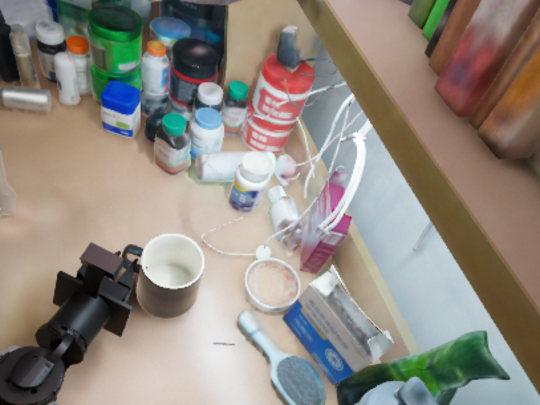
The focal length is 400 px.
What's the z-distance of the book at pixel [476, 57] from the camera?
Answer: Depth: 21.1cm.
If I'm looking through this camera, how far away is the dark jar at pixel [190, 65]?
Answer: The depth is 76.7cm.
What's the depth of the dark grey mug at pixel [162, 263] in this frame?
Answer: Estimated at 63.2cm.
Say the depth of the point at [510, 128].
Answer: 20.3cm or so.
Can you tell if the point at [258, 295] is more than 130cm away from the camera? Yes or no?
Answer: No
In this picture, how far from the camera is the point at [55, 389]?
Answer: Approximately 37.8cm.
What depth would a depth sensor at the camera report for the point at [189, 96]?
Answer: The depth is 81.5cm.
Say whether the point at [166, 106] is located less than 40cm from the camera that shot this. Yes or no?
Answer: No
